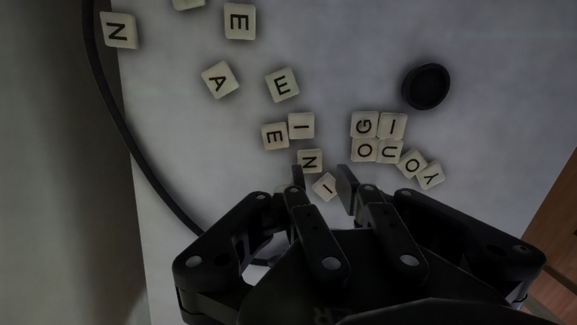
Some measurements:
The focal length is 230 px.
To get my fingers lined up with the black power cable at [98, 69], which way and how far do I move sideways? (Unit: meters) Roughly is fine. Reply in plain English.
0.15 m left to line up with the black power cable at [98, 69].
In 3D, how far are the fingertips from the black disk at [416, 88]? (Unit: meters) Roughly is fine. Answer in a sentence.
The black disk at [416, 88] is 0.10 m away.
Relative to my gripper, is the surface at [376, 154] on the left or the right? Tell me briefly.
Should be right.
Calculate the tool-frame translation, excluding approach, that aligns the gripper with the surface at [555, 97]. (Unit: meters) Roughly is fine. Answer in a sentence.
In the gripper frame, pointing the fingers straight at the surface at [555, 97] calls for a shift of 0.18 m right and 0.06 m up.
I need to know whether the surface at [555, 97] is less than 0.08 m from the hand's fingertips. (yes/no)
No
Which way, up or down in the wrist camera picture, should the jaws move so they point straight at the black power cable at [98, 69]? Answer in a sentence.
Move the hand up.
